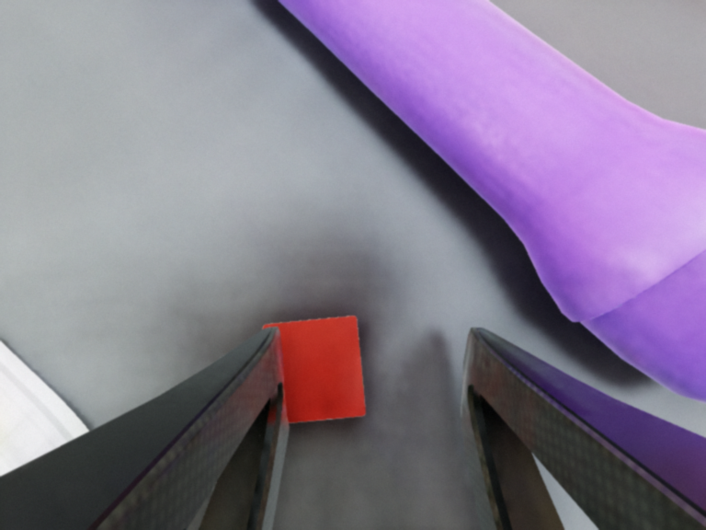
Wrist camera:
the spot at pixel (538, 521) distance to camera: 6.3 cm
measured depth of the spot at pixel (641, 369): 8.5 cm
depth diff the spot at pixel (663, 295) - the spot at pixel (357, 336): -3.1 cm
